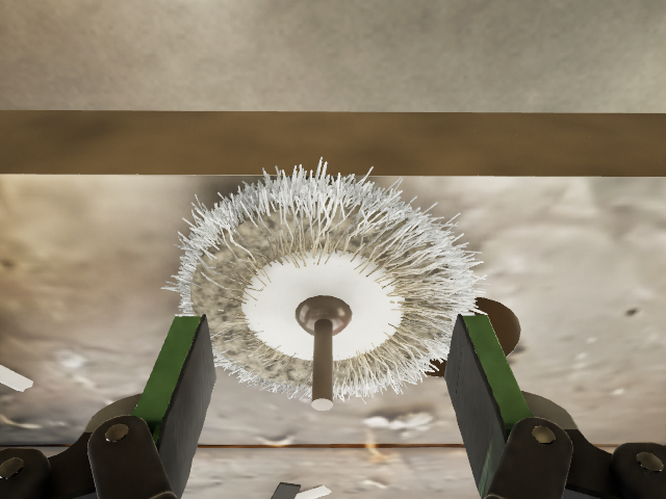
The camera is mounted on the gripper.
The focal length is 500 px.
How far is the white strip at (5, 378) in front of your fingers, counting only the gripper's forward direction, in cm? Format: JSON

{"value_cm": 3.0}

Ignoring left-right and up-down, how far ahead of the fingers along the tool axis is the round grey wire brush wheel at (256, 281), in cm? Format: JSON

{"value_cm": 0.9}

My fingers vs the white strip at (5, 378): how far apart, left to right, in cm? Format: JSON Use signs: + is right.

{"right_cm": -13.1}

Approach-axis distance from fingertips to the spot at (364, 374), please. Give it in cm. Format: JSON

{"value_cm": 1.8}

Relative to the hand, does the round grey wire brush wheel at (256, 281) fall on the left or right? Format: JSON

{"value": "left"}

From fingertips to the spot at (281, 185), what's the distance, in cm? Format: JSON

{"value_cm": 4.7}

